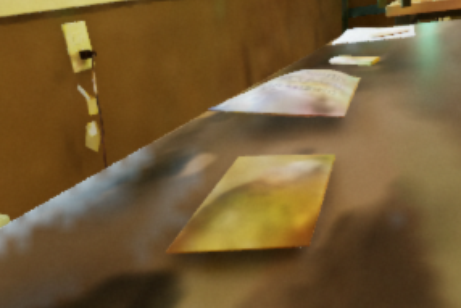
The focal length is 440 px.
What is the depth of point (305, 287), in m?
0.216
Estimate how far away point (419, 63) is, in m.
0.656
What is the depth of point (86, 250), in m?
0.283
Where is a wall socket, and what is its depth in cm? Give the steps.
Location: (78, 36)
Edges: (72, 22), (84, 70)
Span in pixels = √((84 - 72)² + (70 - 22)²) = 49 px
Actual span ≈ 11.9 cm
Depth = focal length · actual span / span in pixels = 440 · 11.9 / 49 = 106.9 cm
